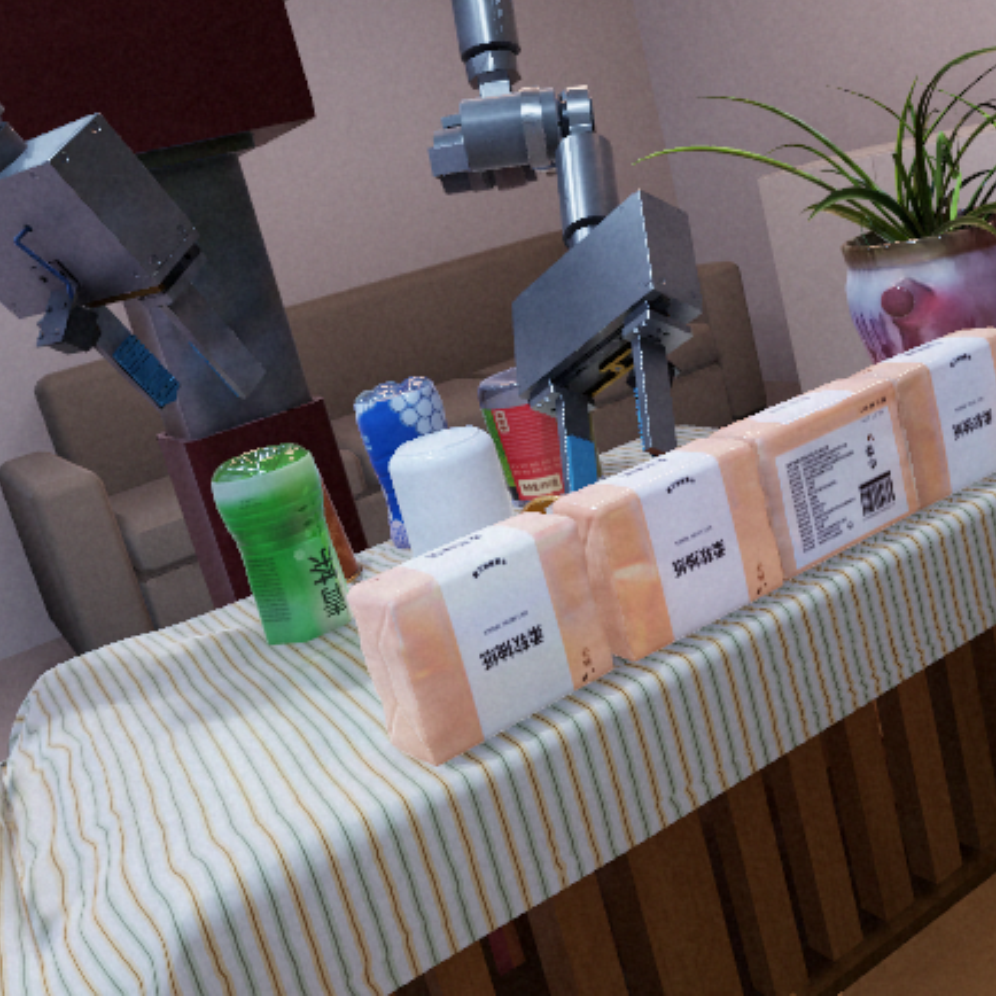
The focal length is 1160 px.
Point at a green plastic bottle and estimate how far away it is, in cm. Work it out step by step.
Pixel: (255, 512)
Edges: (252, 450), (321, 635)
Size in the image = √((321 - 252)² + (635 - 450)²) = 197 px
Actual size ≈ 13.2 cm
Depth = focal length · actual size / size in the image = 1160 · 13.2 / 197 = 77.7 cm
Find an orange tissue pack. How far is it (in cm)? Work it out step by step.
Pixel: (450, 662)
Edges: (374, 684), (591, 591)
Size in the image = √((591 - 374)² + (684 - 591)²) = 236 px
Actual size ≈ 11.5 cm
Depth = focal length · actual size / size in the image = 1160 · 11.5 / 236 = 56.5 cm
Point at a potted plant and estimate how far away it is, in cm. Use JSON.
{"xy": [891, 265], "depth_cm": 91.9}
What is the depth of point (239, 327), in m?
1.064
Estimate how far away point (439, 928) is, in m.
0.516
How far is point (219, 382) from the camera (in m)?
1.057
